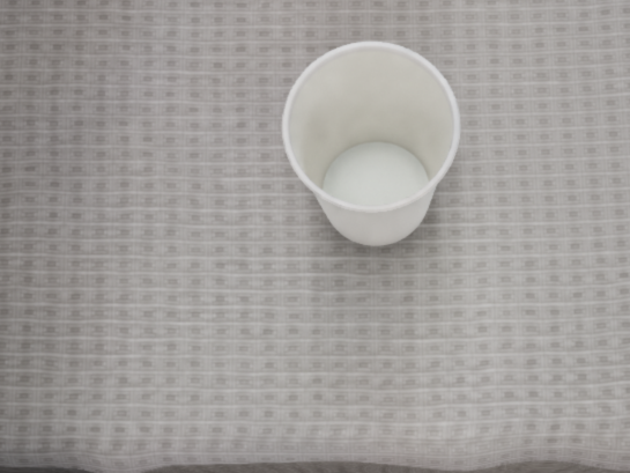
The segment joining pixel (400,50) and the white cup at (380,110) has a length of 64 mm.
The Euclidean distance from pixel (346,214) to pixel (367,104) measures 65 mm.
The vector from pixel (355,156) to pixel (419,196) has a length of 114 mm.
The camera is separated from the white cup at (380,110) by 695 mm.
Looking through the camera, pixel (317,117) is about 673 mm away.
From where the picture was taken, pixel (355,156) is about 727 mm away.
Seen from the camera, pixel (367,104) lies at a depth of 689 mm.
